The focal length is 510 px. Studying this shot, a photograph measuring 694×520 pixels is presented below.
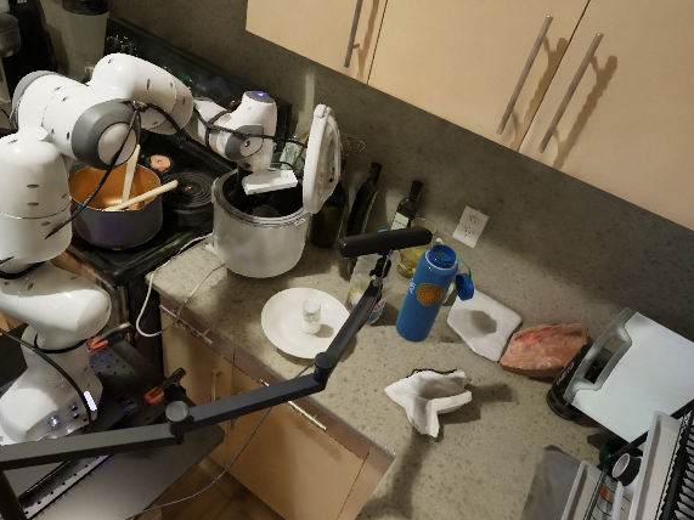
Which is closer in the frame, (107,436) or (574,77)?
(107,436)

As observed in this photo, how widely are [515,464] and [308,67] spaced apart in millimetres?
1171

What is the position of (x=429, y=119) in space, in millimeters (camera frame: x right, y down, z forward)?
(216, -369, 1359)

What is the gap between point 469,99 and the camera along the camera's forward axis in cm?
97.8

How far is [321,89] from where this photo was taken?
1.494 m

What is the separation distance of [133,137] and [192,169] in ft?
3.009

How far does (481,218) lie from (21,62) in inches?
65.93

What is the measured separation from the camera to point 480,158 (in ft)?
4.379

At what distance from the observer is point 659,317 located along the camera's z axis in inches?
50.59

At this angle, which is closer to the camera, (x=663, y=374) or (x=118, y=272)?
(x=663, y=374)

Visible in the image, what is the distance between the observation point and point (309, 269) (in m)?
1.489

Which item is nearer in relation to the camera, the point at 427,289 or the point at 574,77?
the point at 574,77

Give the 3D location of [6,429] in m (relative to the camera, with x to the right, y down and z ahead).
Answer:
(-0.688, 0.342, 1.011)

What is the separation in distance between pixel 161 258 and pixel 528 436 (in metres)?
1.022

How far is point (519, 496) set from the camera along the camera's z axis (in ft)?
3.604

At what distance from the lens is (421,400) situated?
1.177 meters

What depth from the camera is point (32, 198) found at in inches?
29.61
